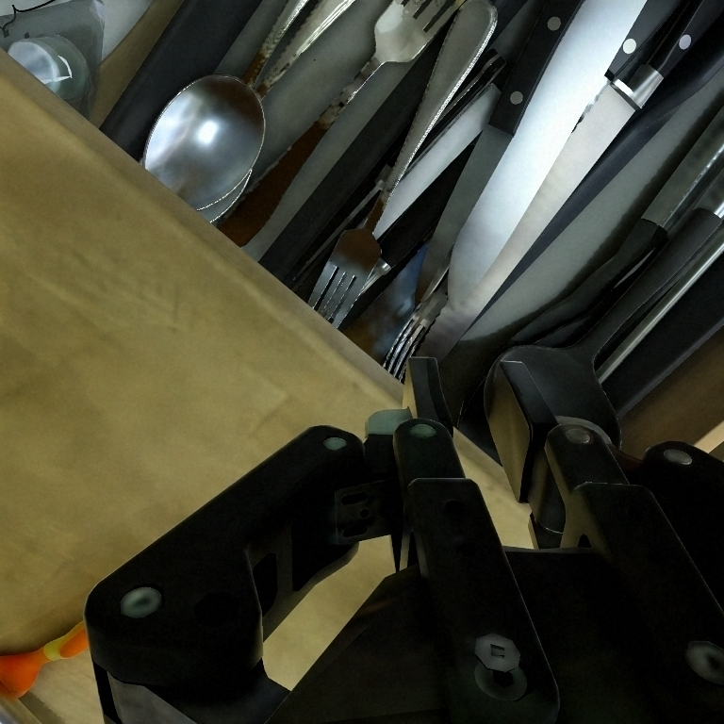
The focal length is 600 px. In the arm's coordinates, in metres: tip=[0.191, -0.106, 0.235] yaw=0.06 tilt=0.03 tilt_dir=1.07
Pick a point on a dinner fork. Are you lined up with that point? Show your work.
Dinner fork: at (355, 256)
Spot straight below the gripper: (400, 241)
Gap right in the picture ≈ -0.027 m
Gap up in the picture ≈ -0.010 m
Picture right, in the arm's axes = (cos(yaw), sin(yaw)) = (cos(0.06), sin(0.06)) = (0.998, 0.060)
Picture up, in the arm's axes = (-sin(yaw), cos(yaw)) = (-0.060, 0.998)
Move = gap right * picture right + gap up * picture up = -0.027 * (0.998, 0.060) + (-0.010) * (-0.060, 0.998) = (-0.026, -0.012) m
Goal = tip + move = (0.191, -0.106) + (-0.026, -0.012) = (0.165, -0.118) m
Distance to move = sqrt((-0.026)^2 + (-0.012)^2) = 0.029 m
Lined up (within 0.02 m)? 0.029 >= 0.02, so no
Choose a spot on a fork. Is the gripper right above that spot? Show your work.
Fork: at (400, 26)
Spot straight below the gripper: (400, 241)
Gap right in the picture ≈ -0.008 m
Gap up in the picture ≈ 0.115 m
Picture right, in the arm's axes = (cos(yaw), sin(yaw)) = (cos(0.06), sin(0.06)) = (0.998, 0.060)
Picture up, in the arm's axes = (-sin(yaw), cos(yaw)) = (-0.060, 0.998)
Move = gap right * picture right + gap up * picture up = -0.008 * (0.998, 0.060) + 0.115 * (-0.060, 0.998) = (-0.015, 0.114) m
Goal = tip + move = (0.191, -0.106) + (-0.015, 0.114) = (0.176, 0.008) m
Distance to move = sqrt((-0.015)^2 + 0.114^2) = 0.115 m
Lined up (within 0.02 m)? 0.115 >= 0.02, so no
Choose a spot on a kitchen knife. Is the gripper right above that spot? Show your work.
Kitchen knife: at (507, 112)
Spot straight below the gripper: (400, 241)
Gap right in the picture ≈ 0.053 m
Gap up in the picture ≈ 0.074 m
Picture right, in the arm's axes = (cos(yaw), sin(yaw)) = (cos(0.06), sin(0.06)) = (0.998, 0.060)
Picture up, in the arm's axes = (-sin(yaw), cos(yaw)) = (-0.060, 0.998)
Move = gap right * picture right + gap up * picture up = 0.053 * (0.998, 0.060) + 0.074 * (-0.060, 0.998) = (0.048, 0.077) m
Goal = tip + move = (0.191, -0.106) + (0.048, 0.077) = (0.239, -0.029) m
Distance to move = sqrt(0.048^2 + 0.077^2) = 0.091 m
Lined up (within 0.02 m)? 0.091 >= 0.02, so no
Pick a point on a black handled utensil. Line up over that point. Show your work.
Black handled utensil: at (483, 73)
Spot straight below the gripper: (400, 241)
Gap right in the picture ≈ 0.038 m
Gap up in the picture ≈ 0.093 m
Picture right, in the arm's axes = (cos(yaw), sin(yaw)) = (cos(0.06), sin(0.06)) = (0.998, 0.060)
Picture up, in the arm's axes = (-sin(yaw), cos(yaw)) = (-0.060, 0.998)
Move = gap right * picture right + gap up * picture up = 0.038 * (0.998, 0.060) + 0.093 * (-0.060, 0.998) = (0.032, 0.095) m
Goal = tip + move = (0.191, -0.106) + (0.032, 0.095) = (0.223, -0.011) m
Distance to move = sqrt(0.032^2 + 0.095^2) = 0.100 m
Lined up already (within 0.02 m)? 0.100 >= 0.02, so no
